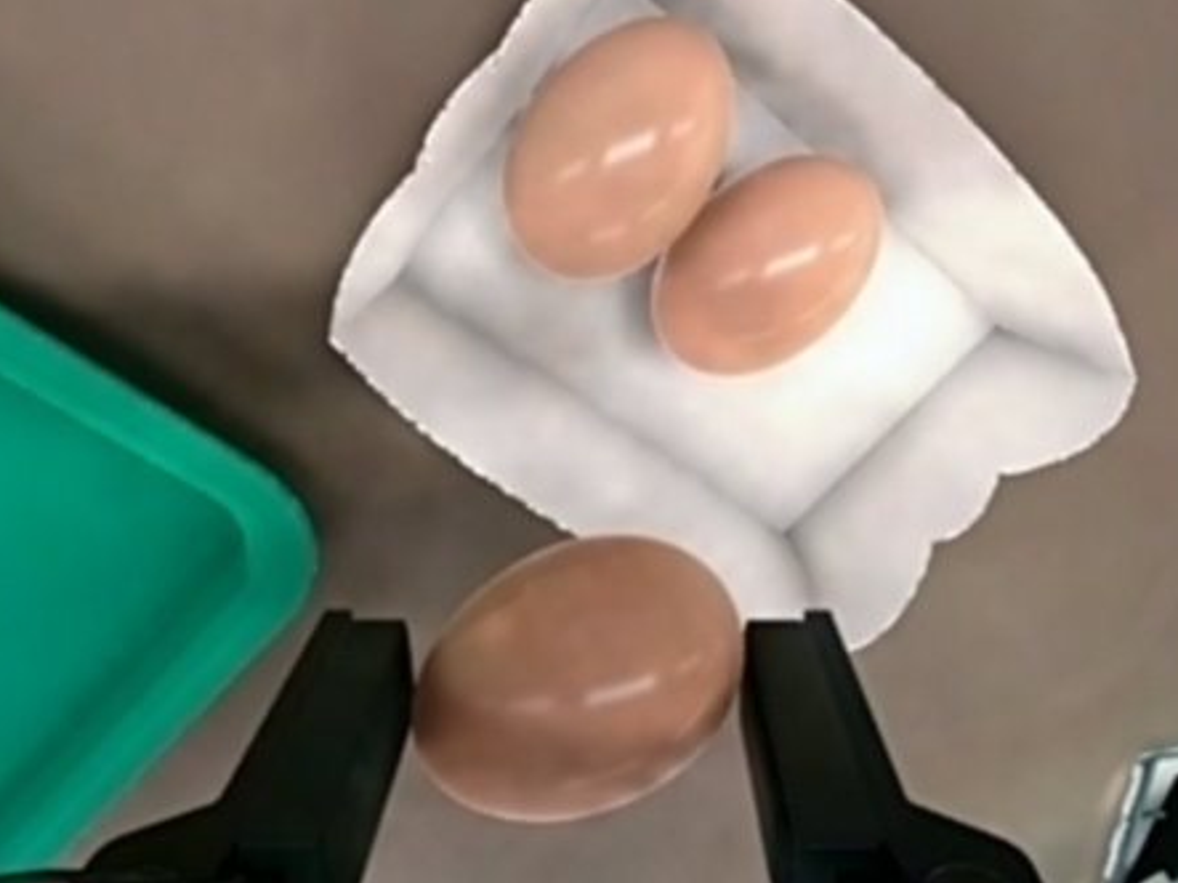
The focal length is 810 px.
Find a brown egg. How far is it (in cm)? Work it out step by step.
Pixel: (506, 716)
Edge pixels: (420, 759), (733, 602)
Apparent span = sqrt((733 - 420)^2 + (759 - 602)^2) = 350 px
True span ≈ 5.5 cm
Distance from the camera = focal length * true span / apparent span = 810 * 5.5 / 350 = 12.7 cm
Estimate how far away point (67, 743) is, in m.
0.243
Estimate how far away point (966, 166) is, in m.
0.176
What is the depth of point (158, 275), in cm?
19.5
